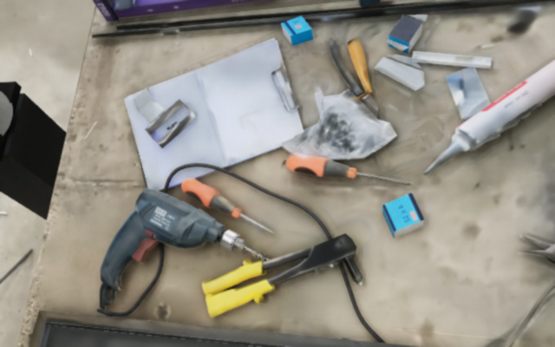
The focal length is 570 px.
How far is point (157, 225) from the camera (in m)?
0.924
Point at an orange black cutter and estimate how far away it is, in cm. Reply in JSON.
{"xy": [355, 49], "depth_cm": 104.4}
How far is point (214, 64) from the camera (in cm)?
109.3
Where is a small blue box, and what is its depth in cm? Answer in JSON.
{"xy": [407, 208], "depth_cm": 89.2}
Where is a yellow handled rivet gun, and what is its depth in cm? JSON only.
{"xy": [320, 259], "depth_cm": 88.8}
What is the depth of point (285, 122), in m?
1.015
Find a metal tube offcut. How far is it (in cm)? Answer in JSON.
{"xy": [156, 126], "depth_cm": 104.9}
